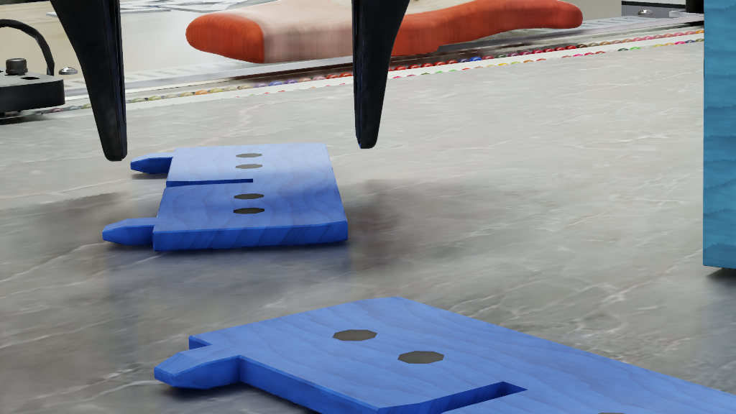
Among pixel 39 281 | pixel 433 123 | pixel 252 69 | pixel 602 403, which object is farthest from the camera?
pixel 252 69

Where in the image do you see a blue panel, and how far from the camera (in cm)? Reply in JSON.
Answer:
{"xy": [195, 208], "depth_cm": 45.0}

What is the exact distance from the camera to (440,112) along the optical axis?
652mm

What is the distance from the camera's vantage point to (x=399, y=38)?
830mm

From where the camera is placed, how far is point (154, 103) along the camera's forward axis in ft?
2.416

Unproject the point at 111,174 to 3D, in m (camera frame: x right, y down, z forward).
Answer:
(-0.080, -0.010, 0.542)

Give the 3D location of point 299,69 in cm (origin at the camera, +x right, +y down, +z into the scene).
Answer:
(-3.3, -6.6, 84.0)

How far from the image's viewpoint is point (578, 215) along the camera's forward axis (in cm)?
45.4

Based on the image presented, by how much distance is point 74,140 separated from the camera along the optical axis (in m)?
0.613

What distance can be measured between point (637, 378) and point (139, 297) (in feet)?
0.433

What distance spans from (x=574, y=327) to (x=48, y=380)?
0.339ft

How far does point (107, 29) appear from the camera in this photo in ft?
1.574

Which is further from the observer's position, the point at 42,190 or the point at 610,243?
the point at 42,190

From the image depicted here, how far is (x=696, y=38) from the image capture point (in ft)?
2.991

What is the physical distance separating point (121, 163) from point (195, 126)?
0.077 meters

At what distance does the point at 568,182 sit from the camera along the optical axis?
501 mm

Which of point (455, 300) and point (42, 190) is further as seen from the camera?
point (42, 190)

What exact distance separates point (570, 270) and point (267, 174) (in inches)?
5.14
